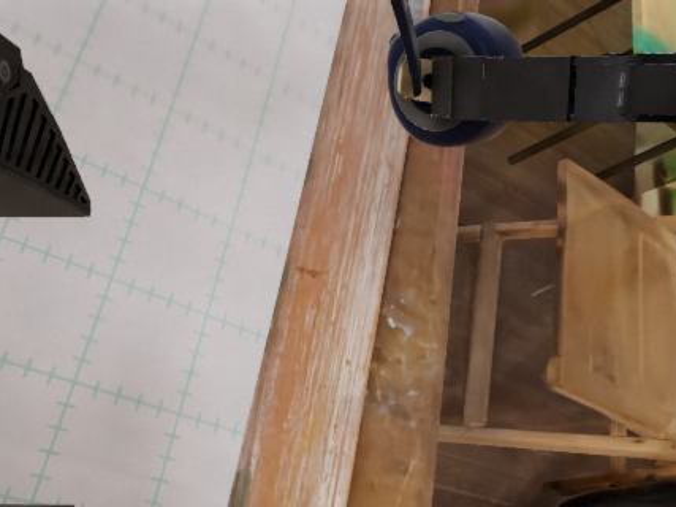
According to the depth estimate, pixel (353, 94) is 46 cm from the camera.
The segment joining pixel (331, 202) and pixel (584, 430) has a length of 142 cm.
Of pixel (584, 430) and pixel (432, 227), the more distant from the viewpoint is pixel (584, 430).
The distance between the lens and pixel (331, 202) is 43 cm.
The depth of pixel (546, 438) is 119 cm.
